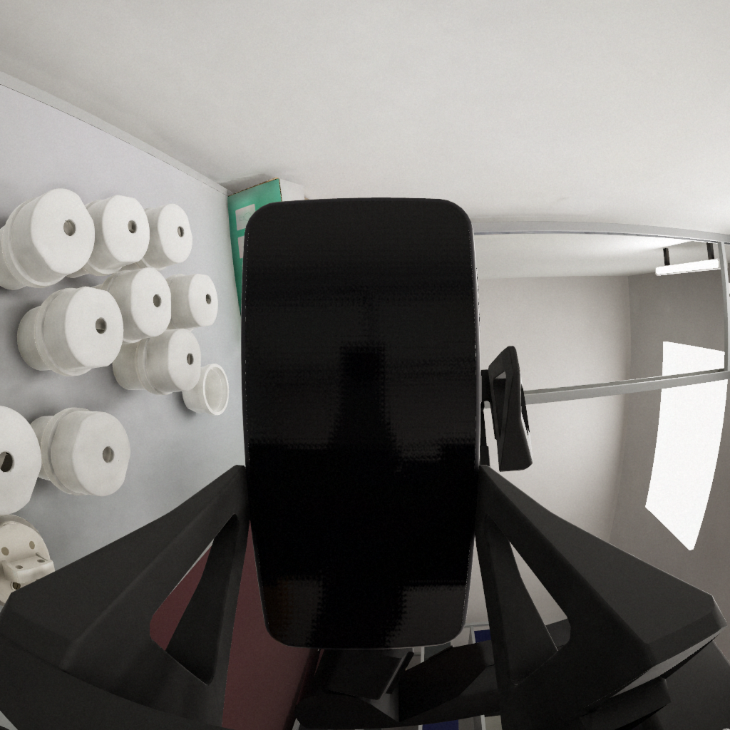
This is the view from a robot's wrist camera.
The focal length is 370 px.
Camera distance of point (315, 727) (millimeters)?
Point (315, 727) sits about 285 mm away.
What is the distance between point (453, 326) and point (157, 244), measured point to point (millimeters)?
The distance is about 221 mm.
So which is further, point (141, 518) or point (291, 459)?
Point (141, 518) is further away.
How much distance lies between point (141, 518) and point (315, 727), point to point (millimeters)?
About 322 mm apart.
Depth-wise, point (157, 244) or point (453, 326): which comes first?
point (453, 326)
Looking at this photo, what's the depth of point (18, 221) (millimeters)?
About 116 mm.
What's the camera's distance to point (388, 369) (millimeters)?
Estimated at 100 mm.
